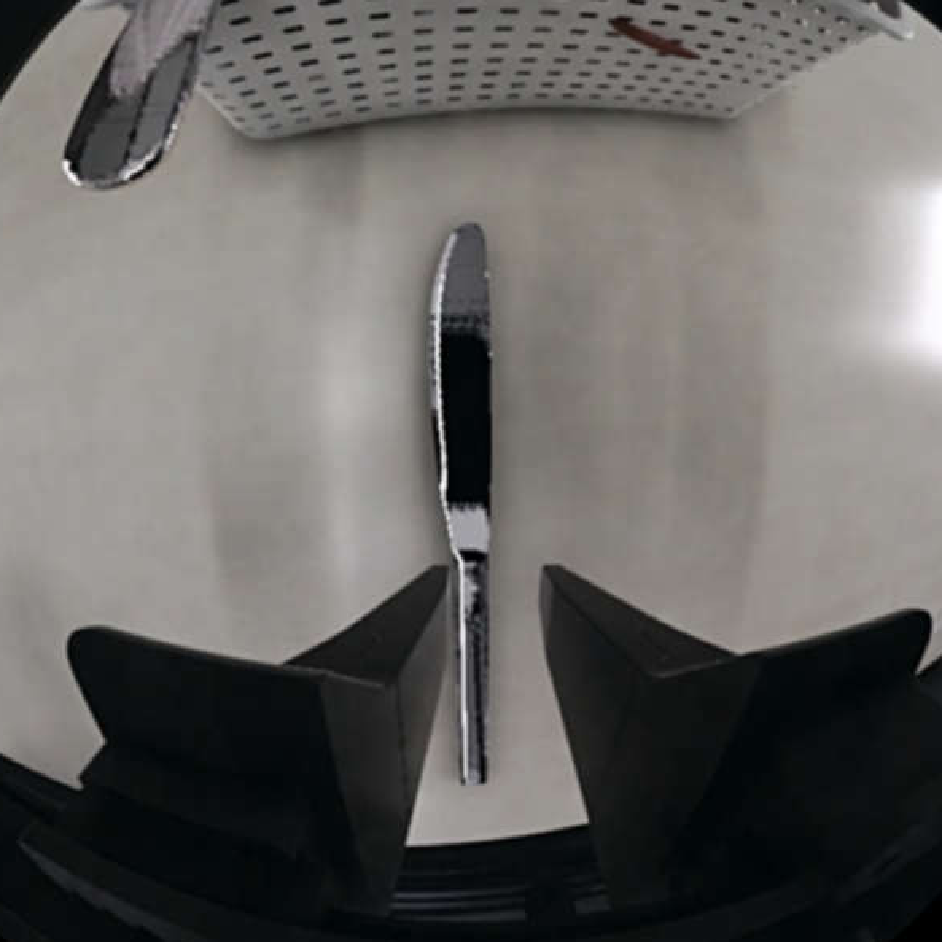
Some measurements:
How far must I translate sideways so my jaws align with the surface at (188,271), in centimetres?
left by 9.8 centimetres
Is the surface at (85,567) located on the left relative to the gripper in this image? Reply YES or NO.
YES
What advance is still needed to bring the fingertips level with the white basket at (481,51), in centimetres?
1.6 centimetres
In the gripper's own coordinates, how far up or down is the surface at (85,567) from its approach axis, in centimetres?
down by 2.7 centimetres
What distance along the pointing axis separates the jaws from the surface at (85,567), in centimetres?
3.0 centimetres
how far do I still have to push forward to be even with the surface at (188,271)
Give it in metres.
0.042 metres
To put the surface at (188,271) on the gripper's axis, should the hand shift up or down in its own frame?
up
